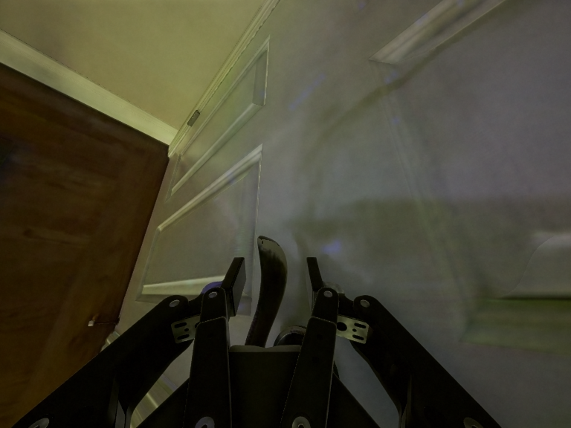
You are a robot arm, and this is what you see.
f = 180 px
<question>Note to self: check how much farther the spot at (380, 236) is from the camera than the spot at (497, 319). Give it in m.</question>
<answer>Close to 0.043 metres.</answer>
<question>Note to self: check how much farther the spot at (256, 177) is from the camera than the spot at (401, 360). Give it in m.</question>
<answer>Close to 0.233 metres.</answer>
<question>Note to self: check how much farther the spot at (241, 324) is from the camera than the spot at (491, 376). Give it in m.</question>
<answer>Close to 0.125 metres.</answer>
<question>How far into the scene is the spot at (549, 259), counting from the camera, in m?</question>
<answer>About 0.086 metres from the camera.</answer>
